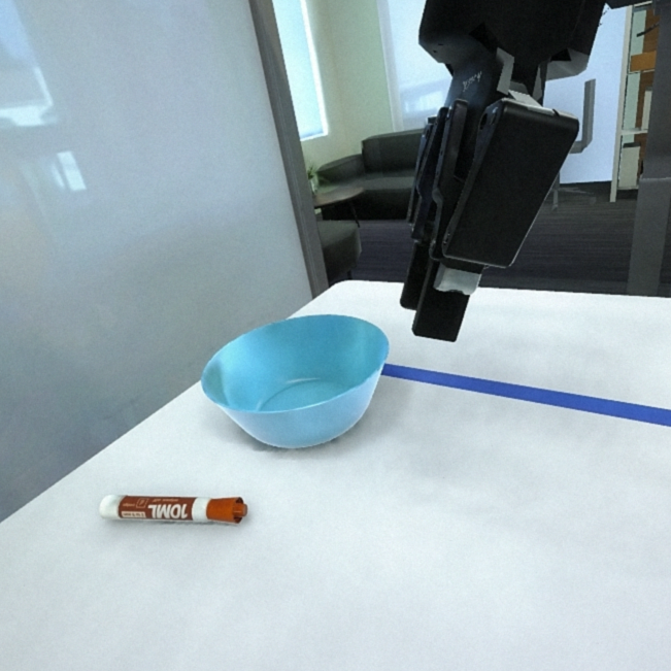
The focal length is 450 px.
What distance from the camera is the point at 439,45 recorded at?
0.190 meters

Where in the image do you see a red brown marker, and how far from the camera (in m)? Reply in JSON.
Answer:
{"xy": [196, 507], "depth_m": 0.347}

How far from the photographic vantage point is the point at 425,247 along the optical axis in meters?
0.245

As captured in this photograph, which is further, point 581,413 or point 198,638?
point 581,413

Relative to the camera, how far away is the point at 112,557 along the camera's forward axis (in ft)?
1.122

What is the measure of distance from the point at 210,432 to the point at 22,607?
0.187 metres

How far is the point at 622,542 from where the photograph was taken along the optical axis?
281 millimetres

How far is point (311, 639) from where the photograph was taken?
0.867ft

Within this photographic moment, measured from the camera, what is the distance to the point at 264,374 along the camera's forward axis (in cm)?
49.8

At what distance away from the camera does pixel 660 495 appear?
305 millimetres

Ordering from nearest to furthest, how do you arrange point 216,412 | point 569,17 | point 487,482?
point 569,17 < point 487,482 < point 216,412

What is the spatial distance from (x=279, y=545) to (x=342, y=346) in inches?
8.75

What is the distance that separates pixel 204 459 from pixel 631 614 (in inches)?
13.08

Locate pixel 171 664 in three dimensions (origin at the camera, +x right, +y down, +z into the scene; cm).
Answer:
(-9.3, 18.6, 26.6)

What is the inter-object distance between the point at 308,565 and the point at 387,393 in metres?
0.198

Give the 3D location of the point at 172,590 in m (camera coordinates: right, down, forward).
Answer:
(-0.107, 0.168, 0.309)

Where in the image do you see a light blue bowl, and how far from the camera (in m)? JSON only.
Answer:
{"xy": [283, 383], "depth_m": 0.507}

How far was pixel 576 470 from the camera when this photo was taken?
336 mm

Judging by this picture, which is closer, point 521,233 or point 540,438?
point 521,233
